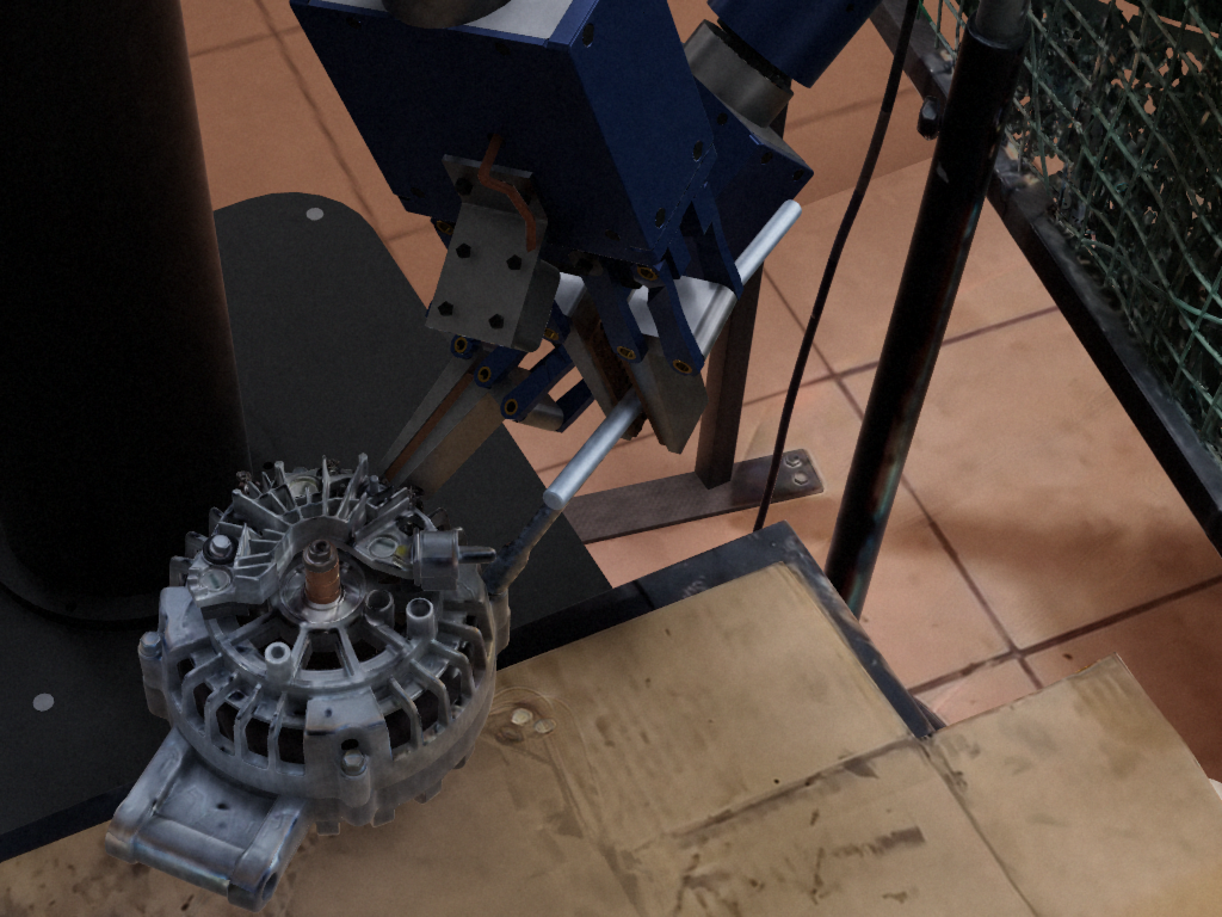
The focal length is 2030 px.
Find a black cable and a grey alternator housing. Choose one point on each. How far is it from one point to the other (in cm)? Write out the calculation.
Black cable: pixel (778, 449), depth ≈ 136.0 cm
Grey alternator housing: pixel (389, 653), depth ≈ 74.1 cm
Gap in the image plane ≈ 20.8 cm
Depth gap = 136.0 − 74.1 = 61.9 cm
Straight-line distance = √(gap in the image plane² + depth gap²) = √(20.8² + 61.9²) = 65.3 cm
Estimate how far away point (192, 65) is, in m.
2.14
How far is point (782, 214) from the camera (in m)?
0.68
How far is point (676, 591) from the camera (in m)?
0.92
